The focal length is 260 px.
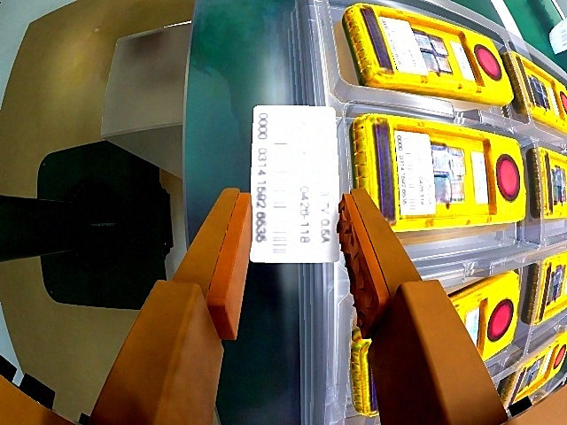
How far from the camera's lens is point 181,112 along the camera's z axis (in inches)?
14.34

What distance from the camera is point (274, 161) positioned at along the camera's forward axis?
7.0 centimetres

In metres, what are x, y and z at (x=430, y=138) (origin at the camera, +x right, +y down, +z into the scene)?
(0.084, -0.043, 0.129)

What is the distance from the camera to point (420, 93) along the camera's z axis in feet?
0.445

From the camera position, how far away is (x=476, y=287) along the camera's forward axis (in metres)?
0.133

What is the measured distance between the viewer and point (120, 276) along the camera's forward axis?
62.1cm

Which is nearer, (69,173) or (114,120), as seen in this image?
(114,120)

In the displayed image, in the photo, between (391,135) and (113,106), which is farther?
(113,106)

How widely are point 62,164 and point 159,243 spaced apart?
444 mm

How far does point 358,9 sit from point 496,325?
8.91 inches

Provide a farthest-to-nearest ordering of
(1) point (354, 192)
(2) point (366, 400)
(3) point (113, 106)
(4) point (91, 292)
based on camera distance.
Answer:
(4) point (91, 292) > (3) point (113, 106) > (2) point (366, 400) > (1) point (354, 192)

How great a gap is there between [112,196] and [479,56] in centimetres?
80.7

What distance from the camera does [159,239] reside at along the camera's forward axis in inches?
25.03

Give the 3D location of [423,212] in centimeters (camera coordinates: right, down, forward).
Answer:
(7.5, 0.0, 12.5)

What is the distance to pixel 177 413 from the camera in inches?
0.84

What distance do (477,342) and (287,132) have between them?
0.188 metres

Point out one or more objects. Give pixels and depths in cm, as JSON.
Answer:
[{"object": "yellow phone", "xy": [470, 71], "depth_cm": 13.4}, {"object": "white label", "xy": [307, 166], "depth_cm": 7.0}]

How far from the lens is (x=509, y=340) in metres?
0.127
